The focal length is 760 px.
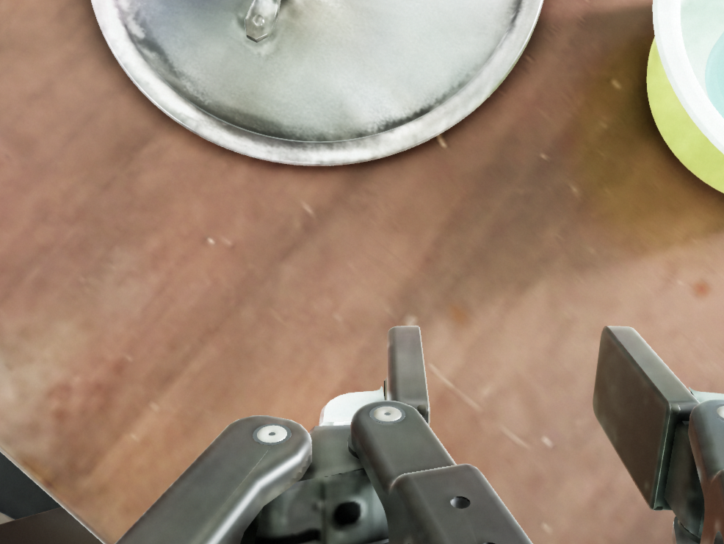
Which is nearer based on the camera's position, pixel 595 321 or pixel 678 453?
pixel 678 453

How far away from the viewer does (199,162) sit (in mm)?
304

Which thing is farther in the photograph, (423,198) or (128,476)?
(423,198)

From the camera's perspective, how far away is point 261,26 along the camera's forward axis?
0.998 ft

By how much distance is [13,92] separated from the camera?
30.6cm

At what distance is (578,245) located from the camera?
30.2 cm

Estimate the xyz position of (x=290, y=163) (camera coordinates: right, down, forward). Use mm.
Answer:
(-28, -43, 301)

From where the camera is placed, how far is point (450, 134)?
1.015 ft

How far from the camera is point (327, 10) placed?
30.7 cm

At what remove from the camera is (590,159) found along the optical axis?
1.015ft

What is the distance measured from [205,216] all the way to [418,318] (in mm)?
93

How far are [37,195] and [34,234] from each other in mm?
16

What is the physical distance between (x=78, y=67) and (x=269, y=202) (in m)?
0.097

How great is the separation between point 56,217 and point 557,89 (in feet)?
0.685

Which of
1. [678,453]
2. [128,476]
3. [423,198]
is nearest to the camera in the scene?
[678,453]

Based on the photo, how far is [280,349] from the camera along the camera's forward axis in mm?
291

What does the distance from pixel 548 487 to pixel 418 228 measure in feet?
0.360

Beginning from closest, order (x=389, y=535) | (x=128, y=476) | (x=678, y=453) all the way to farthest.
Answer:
(x=389, y=535)
(x=678, y=453)
(x=128, y=476)

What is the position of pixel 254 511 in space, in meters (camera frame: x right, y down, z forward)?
(-0.015, 0.033, 0.105)

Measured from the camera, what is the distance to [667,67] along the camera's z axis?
25.3 centimetres

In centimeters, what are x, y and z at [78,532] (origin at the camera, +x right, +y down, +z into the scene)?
(-28.4, 26.1, 76.2)

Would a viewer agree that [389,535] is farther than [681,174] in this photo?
No

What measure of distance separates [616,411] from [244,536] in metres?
0.081
